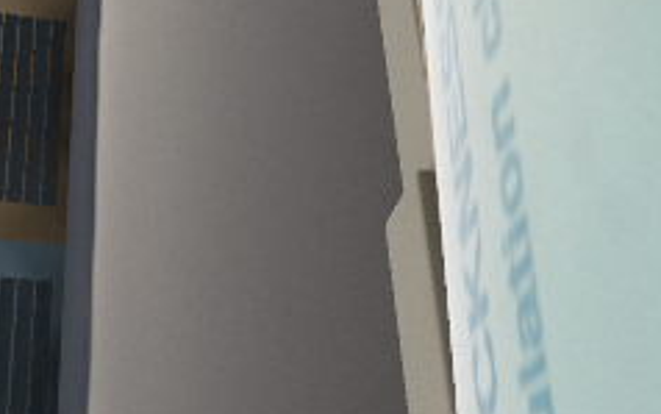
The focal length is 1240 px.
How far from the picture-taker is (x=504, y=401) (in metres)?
0.068

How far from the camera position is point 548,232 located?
0.060m

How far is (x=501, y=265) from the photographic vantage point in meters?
0.068

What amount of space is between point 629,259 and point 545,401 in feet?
0.039

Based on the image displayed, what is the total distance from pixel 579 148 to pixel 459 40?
0.070 ft

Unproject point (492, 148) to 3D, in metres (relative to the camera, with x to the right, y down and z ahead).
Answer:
(0.009, -0.003, 0.069)

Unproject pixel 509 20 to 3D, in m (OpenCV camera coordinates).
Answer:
(0.010, -0.010, 0.065)

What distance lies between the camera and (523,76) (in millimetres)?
63

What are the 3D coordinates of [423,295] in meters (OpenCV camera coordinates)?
(0.136, 0.129, 1.783)

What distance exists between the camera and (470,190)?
0.244ft

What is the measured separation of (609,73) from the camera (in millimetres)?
54

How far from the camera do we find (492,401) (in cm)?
7.1

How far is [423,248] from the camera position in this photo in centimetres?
180.2

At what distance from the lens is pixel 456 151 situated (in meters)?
0.079
